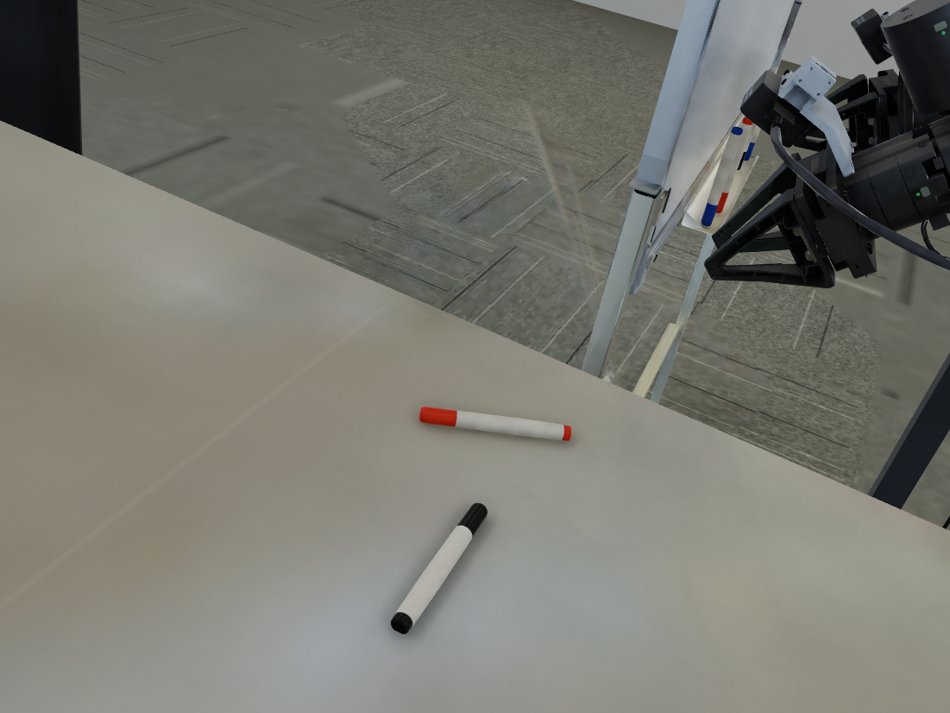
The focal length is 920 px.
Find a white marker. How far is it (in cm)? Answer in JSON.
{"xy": [471, 418], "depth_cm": 58.7}
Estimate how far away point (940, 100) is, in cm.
54.0
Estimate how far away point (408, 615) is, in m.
0.447
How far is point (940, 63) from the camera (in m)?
0.529
